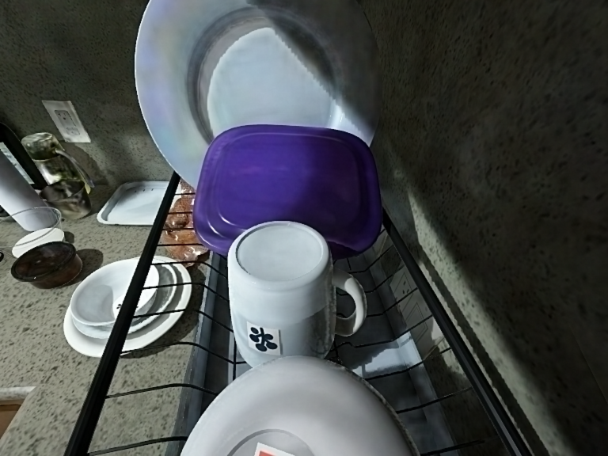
**Question:** point (529,213) or the round dark container located at (47,257) nearer to camera
**Answer:** point (529,213)

**Question:** Quick one: point (378,196) nearer the lens than point (232,269)? True or false?
**Answer:** false

**Question:** Which has more distance from the camera: point (492,356) or the white mug located at (276,324)?
**Answer:** point (492,356)

**Question:** Looking at this photo, what's the depth of point (398,439), in inches? Roughly is fine.
**Answer:** about 4 inches

